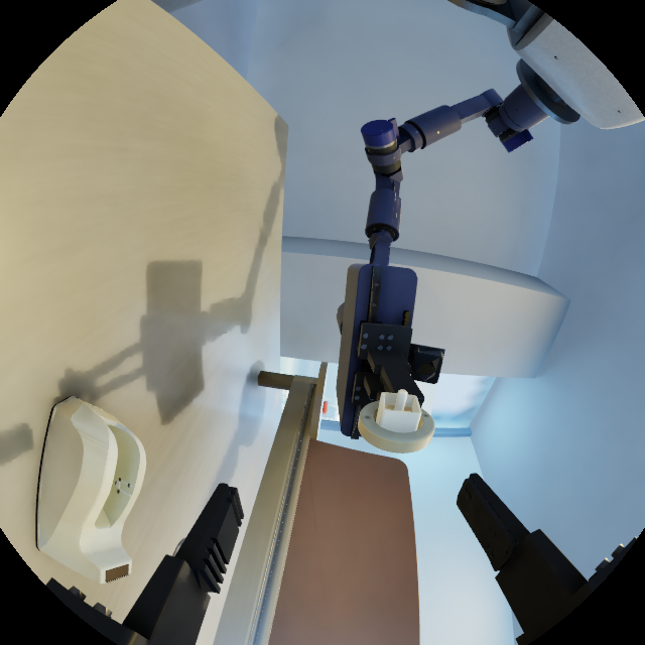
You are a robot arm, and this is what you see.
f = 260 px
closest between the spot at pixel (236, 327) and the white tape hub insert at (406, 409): the white tape hub insert at (406, 409)
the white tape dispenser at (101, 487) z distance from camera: 3.3 in
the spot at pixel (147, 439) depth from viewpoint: 7.7 in
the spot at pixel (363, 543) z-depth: 10.6 in
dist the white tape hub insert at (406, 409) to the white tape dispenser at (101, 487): 6.7 in
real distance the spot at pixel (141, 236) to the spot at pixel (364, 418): 8.3 in
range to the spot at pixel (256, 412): 23.1 in
